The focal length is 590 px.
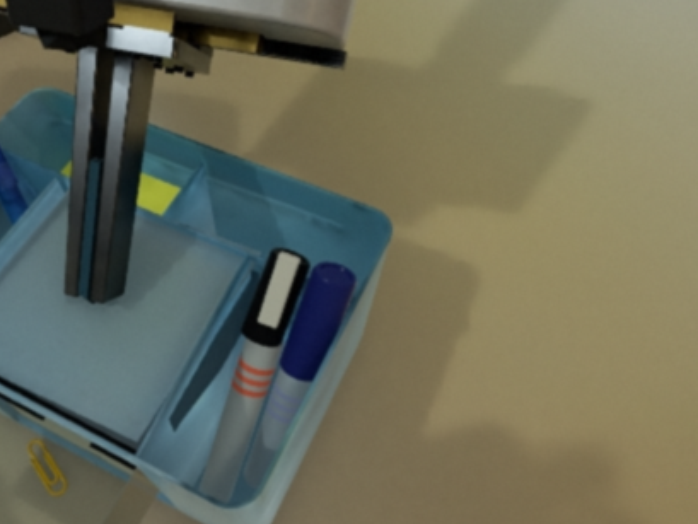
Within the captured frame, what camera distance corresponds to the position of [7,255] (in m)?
0.241

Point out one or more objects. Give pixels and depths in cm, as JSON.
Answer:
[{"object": "black capped marker", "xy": [258, 364], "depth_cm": 24.4}]

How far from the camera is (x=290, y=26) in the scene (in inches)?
7.55

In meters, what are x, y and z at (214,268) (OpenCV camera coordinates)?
(-0.058, 0.004, 0.249)

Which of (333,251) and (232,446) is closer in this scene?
(232,446)

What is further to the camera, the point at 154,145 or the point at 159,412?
the point at 154,145

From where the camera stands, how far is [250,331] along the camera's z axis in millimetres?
237

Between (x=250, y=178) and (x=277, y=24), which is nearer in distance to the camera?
(x=277, y=24)

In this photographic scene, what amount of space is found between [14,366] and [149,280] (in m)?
0.064

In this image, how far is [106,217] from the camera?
0.215 metres

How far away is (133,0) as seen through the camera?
19.2 cm

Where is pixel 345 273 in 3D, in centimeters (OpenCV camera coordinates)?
(-0.3, 0.6, 23.5)

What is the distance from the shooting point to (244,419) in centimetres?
25.3

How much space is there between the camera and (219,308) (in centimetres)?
23.0

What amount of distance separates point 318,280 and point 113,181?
84 millimetres

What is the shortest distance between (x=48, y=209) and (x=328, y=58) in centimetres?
14.2

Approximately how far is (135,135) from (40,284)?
7.8cm

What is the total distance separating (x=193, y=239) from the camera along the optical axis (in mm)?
257
